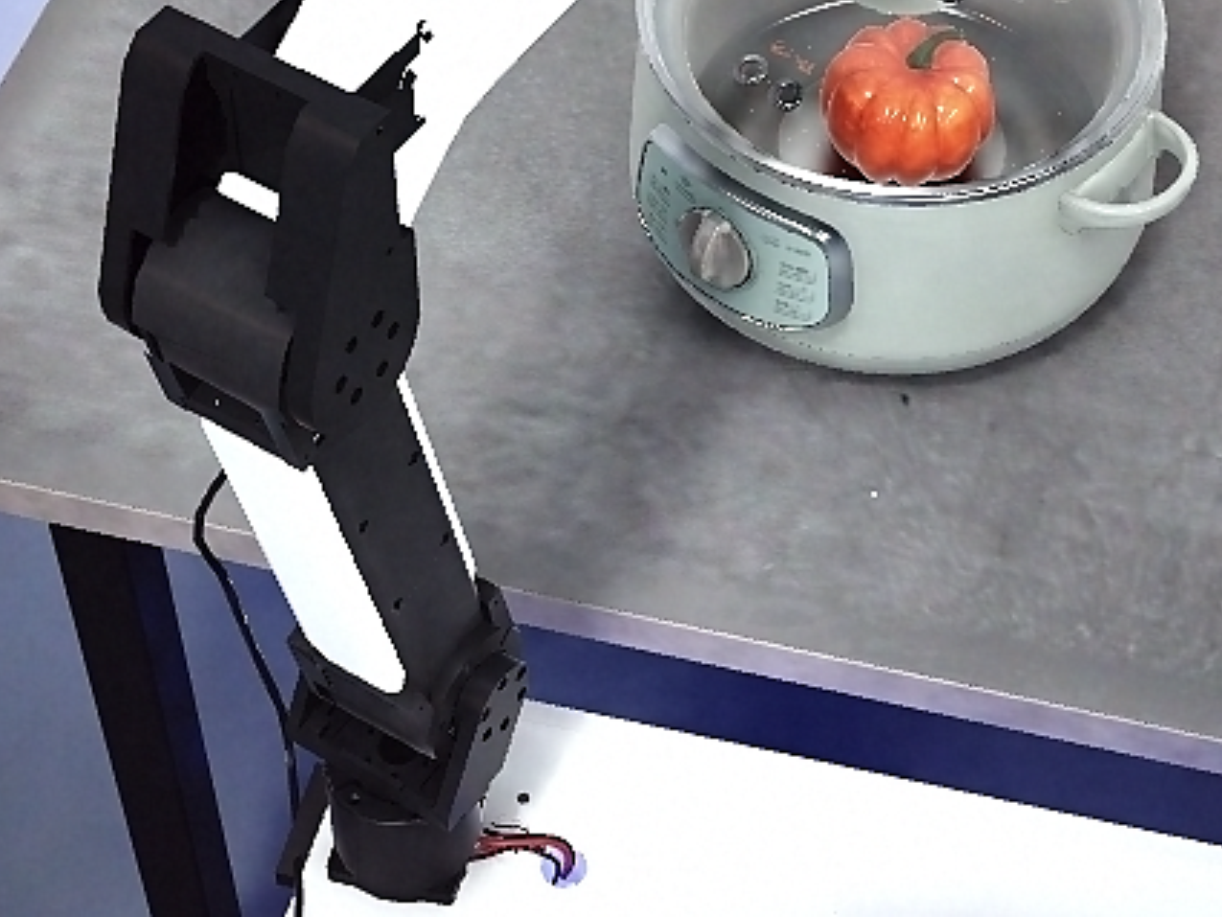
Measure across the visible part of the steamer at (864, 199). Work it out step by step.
True size: about 24.8 cm
Edge pixels: (638, 212), (1192, 181)
Size in pixels = sqrt((1192 - 638)^2 + (212 - 181)^2) = 555 px
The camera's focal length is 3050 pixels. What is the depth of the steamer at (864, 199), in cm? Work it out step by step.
Depth = focal length * true size / size in pixels = 3050 * 24.8 / 555 = 136.3 cm
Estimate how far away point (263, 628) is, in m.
2.24
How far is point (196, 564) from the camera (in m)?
2.28
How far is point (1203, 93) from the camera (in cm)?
153.7
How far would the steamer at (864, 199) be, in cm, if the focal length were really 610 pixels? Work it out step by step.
Depth = focal length * true size / size in pixels = 610 * 24.8 / 555 = 27.3 cm
